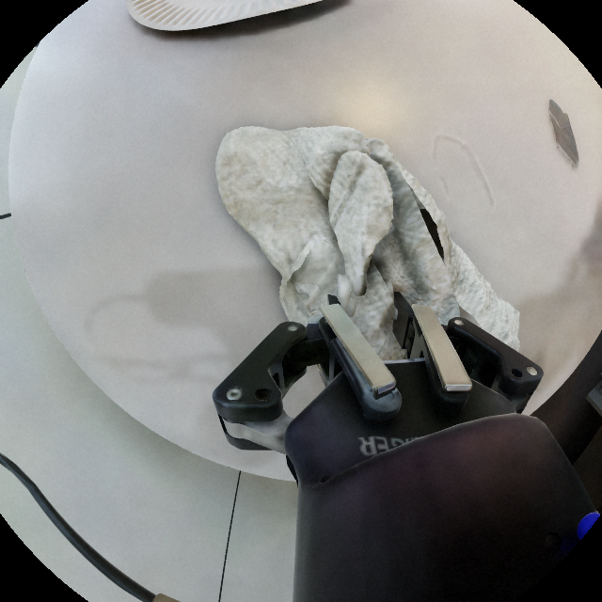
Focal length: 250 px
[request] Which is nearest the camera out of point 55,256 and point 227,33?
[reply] point 227,33
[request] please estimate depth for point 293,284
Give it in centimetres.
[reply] 17.0 centimetres
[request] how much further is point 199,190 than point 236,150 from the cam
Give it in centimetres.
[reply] 2.7 centimetres
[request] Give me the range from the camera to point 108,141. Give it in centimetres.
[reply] 13.5 centimetres
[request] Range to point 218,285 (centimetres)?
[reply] 18.7 centimetres
